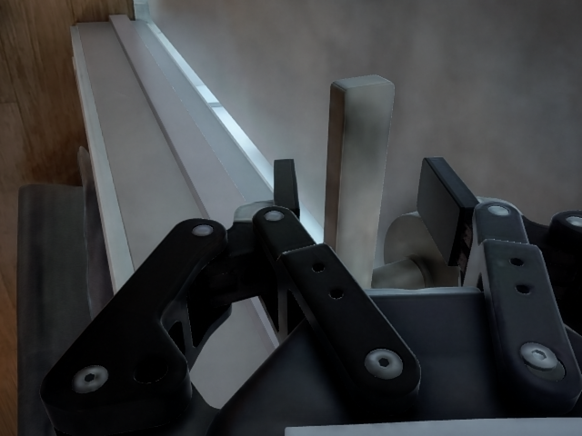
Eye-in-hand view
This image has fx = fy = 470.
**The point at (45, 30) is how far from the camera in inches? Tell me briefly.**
36.5 inches.

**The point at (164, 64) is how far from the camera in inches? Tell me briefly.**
29.0 inches.

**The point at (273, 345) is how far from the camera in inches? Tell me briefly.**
10.5 inches.

